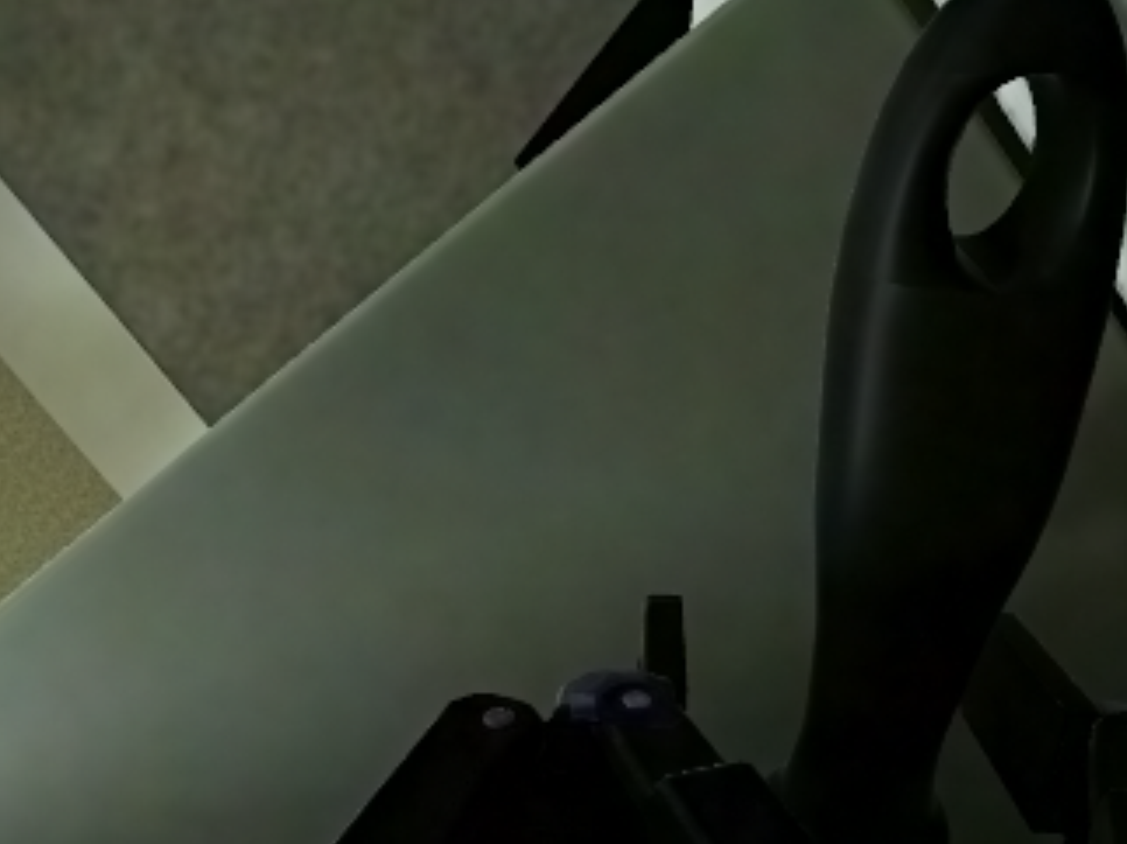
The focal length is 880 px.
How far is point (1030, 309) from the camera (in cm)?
9.6
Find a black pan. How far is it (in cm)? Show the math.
Position in the image: (908, 372)
Endpoints: (822, 376), (1077, 432)
Span in pixels = sqrt((1077 - 822)^2 + (432 - 376)^2) = 261 px
Physical span ≈ 3.1 cm
Depth = focal length * physical span / span in pixels = 880 * 3.1 / 261 = 10.5 cm
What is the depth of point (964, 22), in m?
0.09
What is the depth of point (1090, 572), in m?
0.20
